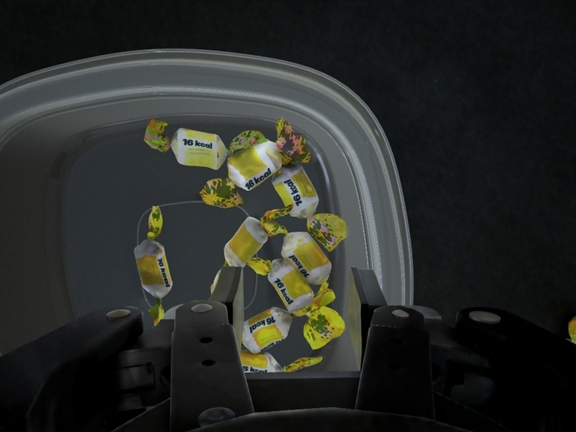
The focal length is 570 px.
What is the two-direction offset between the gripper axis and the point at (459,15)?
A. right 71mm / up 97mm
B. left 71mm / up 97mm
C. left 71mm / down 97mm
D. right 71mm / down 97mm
A. right 71mm / up 97mm
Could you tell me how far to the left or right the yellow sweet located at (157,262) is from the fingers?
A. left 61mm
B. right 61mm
A. left 61mm
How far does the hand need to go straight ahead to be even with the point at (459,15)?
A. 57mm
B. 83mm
B. 83mm
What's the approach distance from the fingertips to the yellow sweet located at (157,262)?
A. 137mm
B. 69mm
B. 69mm
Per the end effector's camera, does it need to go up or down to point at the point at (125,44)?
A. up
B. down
A. up
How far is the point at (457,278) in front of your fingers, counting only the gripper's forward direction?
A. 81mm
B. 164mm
A. 81mm
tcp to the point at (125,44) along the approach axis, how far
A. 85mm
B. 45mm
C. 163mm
A. 85mm
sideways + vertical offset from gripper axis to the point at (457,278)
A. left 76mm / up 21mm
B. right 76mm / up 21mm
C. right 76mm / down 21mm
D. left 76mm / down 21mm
C. right 76mm / down 21mm
